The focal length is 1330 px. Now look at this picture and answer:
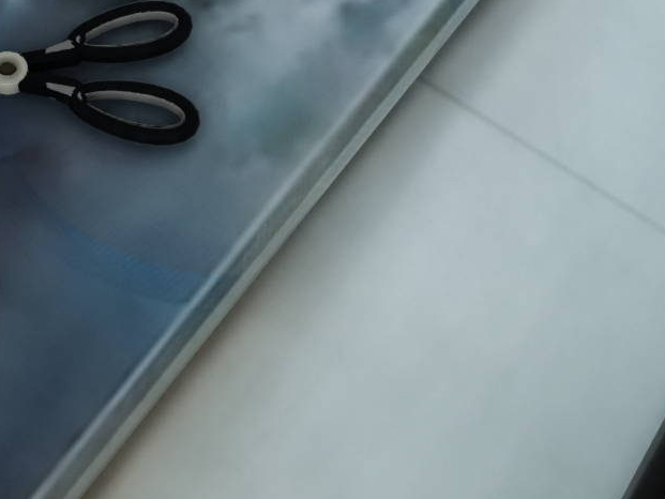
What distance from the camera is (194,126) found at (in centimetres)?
79.7

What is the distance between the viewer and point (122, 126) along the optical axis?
788 millimetres

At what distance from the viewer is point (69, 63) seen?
810mm

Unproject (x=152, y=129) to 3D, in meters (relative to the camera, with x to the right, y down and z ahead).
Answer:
(-0.108, -0.072, 0.791)

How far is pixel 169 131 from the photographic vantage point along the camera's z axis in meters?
0.792

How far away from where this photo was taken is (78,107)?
0.790 m

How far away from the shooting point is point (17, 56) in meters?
0.799

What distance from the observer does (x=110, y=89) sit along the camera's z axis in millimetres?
801

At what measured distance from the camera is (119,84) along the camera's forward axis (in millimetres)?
802

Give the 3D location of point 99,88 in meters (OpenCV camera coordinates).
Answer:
(-0.142, -0.098, 0.799)

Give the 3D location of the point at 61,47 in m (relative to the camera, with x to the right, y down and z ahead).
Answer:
(-0.167, -0.124, 0.808)

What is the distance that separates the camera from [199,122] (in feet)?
2.631
